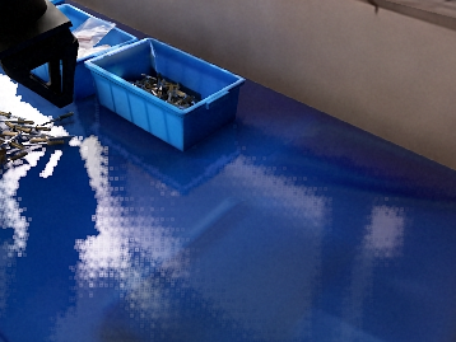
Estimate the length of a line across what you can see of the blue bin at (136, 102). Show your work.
Real span ≈ 16.5 cm
Edges: (90, 59), (230, 122)
Apparent span = √((230 - 90)² + (122 - 59)²) = 154 px
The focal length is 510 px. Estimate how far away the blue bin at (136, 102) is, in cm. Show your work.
Depth = focal length · real span / apparent span = 510 · 16.5 / 154 = 54.6 cm
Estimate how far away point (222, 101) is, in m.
0.512
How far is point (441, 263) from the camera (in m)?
0.414
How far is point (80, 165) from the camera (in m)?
0.478
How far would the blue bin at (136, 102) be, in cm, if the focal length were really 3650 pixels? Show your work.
Depth = focal length · real span / apparent span = 3650 · 16.5 / 154 = 391.1 cm
